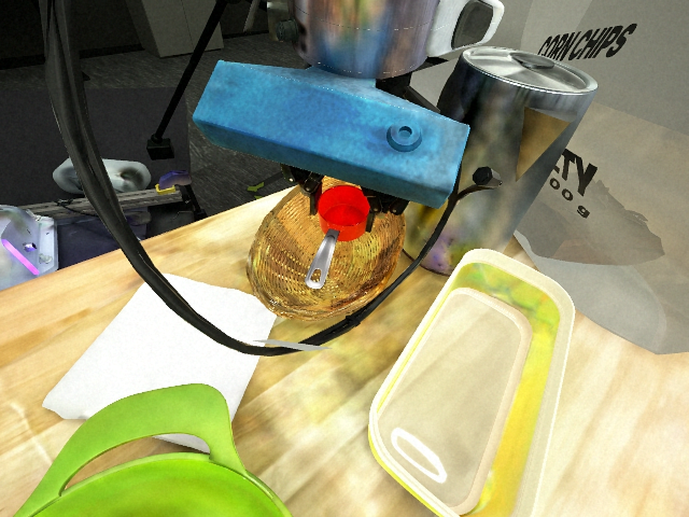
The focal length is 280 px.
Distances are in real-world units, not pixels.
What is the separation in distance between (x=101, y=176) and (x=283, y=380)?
0.218m

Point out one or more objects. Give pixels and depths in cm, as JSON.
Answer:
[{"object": "small red measuring cup", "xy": [338, 205], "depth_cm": 36.0}, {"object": "yellow plastic box", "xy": [475, 369], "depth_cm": 29.2}]

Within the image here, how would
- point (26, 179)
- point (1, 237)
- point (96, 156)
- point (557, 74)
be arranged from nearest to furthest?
1. point (96, 156)
2. point (557, 74)
3. point (1, 237)
4. point (26, 179)

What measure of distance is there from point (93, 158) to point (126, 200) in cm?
63.4

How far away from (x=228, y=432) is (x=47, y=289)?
302 mm

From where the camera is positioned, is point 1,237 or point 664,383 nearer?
point 664,383

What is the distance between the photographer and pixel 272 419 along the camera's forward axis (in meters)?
0.250

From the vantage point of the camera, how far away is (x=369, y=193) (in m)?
0.266

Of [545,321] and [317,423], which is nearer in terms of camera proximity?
[317,423]

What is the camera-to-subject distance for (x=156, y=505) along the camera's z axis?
185 mm

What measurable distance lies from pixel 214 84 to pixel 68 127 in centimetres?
6.6

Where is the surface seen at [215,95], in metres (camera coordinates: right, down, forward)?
(-0.066, -0.084, 0.145)

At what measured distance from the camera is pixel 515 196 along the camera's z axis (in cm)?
28.3

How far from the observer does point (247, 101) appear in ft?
0.473

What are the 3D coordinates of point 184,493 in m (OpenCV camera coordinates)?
(-0.106, 0.156, 0.189)

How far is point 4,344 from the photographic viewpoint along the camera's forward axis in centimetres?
27.0

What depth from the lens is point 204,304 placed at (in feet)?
1.029

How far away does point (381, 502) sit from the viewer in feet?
0.721
